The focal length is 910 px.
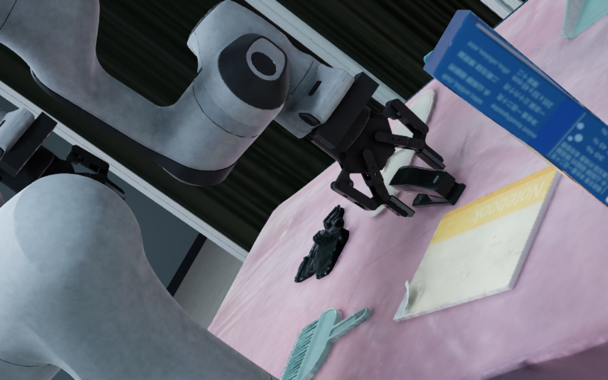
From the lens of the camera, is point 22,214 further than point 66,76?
No

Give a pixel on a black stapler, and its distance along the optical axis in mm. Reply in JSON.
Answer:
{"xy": [433, 184], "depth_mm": 1089}

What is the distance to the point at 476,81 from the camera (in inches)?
26.22

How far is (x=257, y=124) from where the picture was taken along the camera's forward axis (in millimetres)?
990

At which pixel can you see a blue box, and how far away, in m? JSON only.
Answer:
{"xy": [521, 101], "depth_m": 0.673}

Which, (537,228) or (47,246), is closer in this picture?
(47,246)

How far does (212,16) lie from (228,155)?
160 mm

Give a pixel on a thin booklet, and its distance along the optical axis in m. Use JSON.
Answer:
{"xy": [473, 239], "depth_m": 0.963}

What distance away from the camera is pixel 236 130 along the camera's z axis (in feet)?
3.244

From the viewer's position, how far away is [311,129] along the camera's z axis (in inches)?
41.86

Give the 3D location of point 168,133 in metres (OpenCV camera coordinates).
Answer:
(-0.151, -0.063, 1.018)

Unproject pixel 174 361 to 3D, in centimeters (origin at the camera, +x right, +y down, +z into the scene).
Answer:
(-9.6, 12.6, 67.1)

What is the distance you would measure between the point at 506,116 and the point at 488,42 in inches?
2.23

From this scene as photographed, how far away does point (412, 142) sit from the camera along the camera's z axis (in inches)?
44.21

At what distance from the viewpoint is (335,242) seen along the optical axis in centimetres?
137.4

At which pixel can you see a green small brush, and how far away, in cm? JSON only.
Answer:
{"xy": [321, 329], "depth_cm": 120.7}

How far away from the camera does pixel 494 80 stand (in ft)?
2.190

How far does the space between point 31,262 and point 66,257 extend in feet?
0.073

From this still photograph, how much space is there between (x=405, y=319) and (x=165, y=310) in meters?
0.391

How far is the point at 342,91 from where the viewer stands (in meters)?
1.021

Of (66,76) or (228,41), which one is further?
(228,41)
